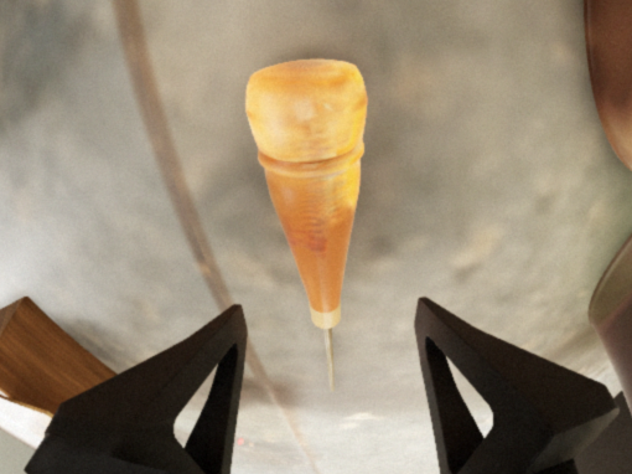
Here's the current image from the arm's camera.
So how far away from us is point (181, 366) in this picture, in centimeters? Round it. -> 7 centimeters
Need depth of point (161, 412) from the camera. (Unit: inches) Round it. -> 2 inches
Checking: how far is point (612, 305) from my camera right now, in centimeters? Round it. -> 16 centimeters
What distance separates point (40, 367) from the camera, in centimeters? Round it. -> 18 centimeters
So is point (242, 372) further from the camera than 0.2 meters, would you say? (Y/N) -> N
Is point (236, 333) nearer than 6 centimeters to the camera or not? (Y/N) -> N
